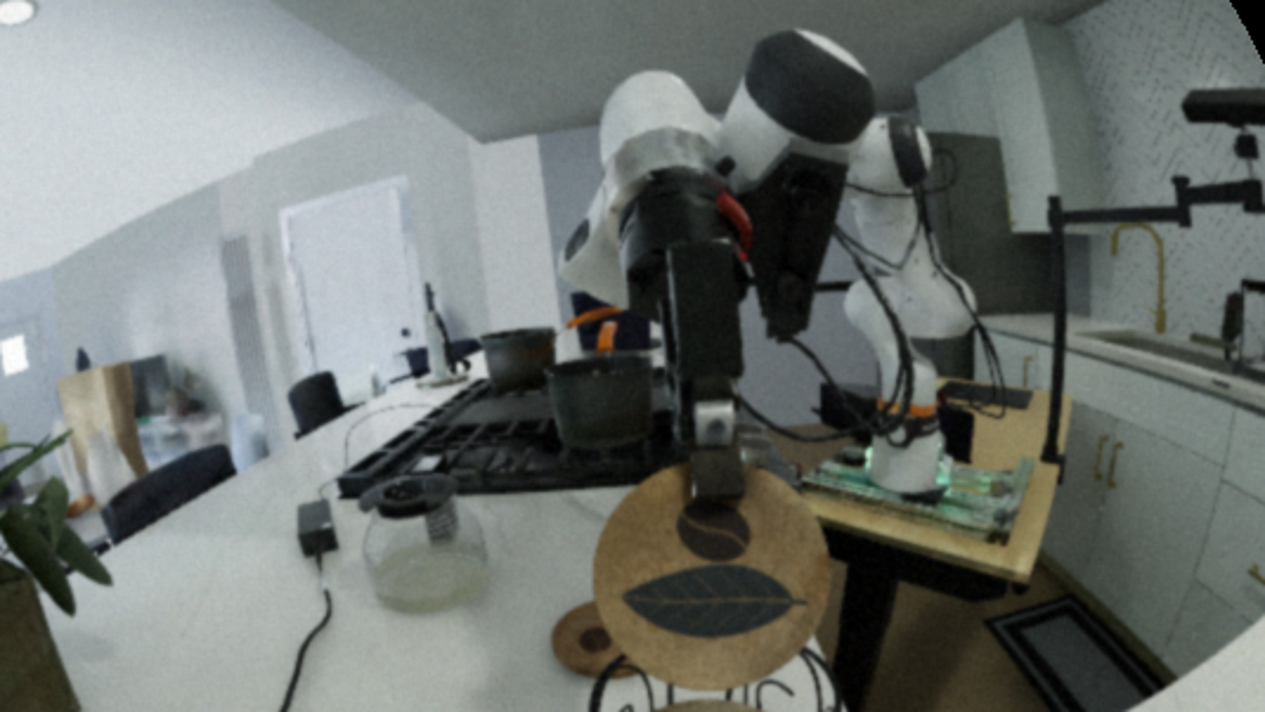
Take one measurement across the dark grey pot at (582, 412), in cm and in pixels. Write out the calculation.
Actual size ≈ 15.3 cm
Opposite edges: (550, 398), (652, 375)
Apparent size = √((652 - 550)² + (398 - 375)²) = 105 px
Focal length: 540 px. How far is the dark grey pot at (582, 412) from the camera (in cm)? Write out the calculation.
Distance = focal length · actual size / apparent size = 540 · 15.3 / 105 = 78.7 cm
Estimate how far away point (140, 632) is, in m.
0.410
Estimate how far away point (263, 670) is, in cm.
37.0
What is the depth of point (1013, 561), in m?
0.625
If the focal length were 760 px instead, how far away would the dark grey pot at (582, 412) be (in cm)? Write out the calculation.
Distance = focal length · actual size / apparent size = 760 · 15.3 / 105 = 110.7 cm
